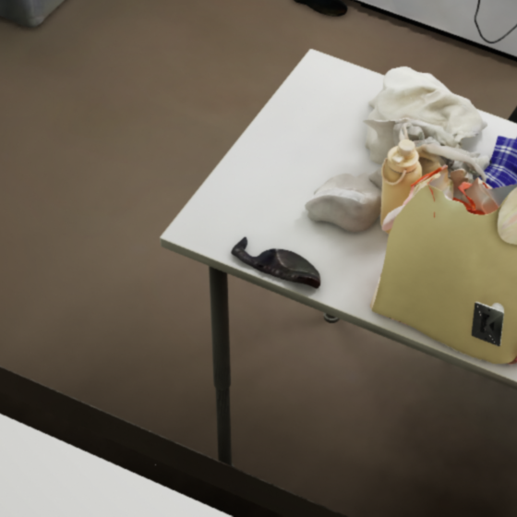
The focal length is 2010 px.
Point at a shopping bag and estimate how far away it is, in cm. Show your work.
Position in the image: (476, 258)
Edges: (447, 346), (485, 182)
Span in pixels = √((485 − 447)² + (346 − 182)²) = 168 px
Physical span ≈ 38.3 cm
Depth = focal length × physical span ÷ span in pixels = 2010 × 38.3 ÷ 168 = 458.2 cm
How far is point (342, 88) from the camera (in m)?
5.13
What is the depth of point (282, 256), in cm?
471.0
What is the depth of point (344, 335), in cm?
577.2
